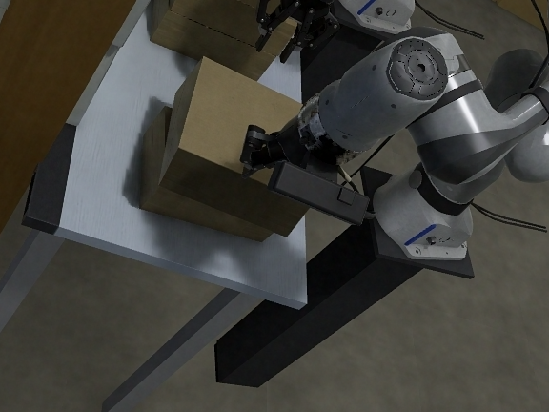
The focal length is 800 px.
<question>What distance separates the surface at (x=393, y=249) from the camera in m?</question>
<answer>Approximately 1.48 m.</answer>
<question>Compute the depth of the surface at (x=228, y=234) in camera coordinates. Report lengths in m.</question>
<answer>Approximately 1.31 m.</answer>
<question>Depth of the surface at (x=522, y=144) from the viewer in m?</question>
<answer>Approximately 1.22 m.</answer>
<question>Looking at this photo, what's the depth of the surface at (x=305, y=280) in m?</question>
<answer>Approximately 1.35 m.</answer>
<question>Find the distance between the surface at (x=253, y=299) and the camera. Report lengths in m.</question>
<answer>Approximately 1.39 m.</answer>
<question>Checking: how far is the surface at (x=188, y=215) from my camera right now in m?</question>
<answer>Approximately 1.26 m.</answer>
